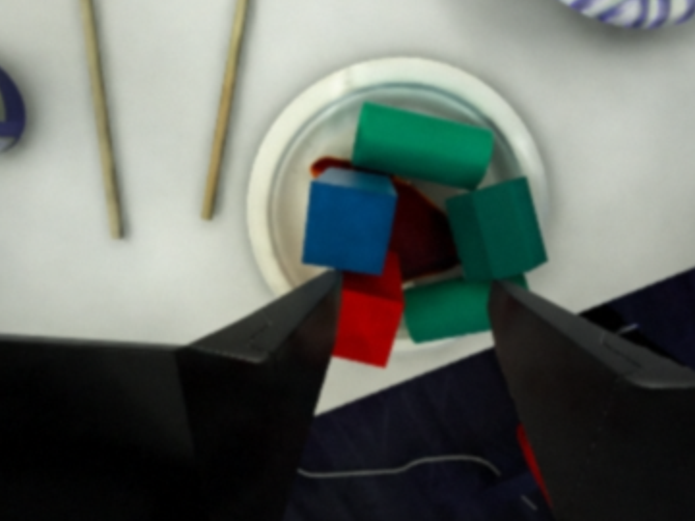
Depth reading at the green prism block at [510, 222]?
152 millimetres.

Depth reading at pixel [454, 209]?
163 millimetres.

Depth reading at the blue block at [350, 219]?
126 millimetres.

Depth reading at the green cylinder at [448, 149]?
155 millimetres.

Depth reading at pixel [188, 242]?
214 millimetres.

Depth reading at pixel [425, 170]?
161 millimetres.

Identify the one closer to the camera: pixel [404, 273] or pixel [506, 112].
Pixel [506, 112].

